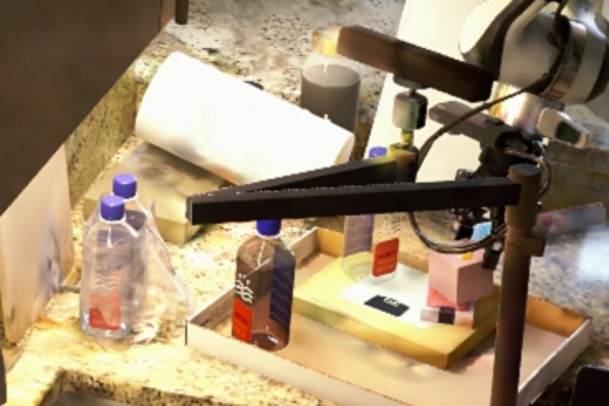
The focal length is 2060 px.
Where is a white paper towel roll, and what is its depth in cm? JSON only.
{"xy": [240, 141], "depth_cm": 280.1}
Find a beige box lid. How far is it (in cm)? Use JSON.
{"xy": [414, 396], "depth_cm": 246.4}
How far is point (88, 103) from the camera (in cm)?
176.0
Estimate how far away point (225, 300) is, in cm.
259.5
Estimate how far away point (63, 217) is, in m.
2.652
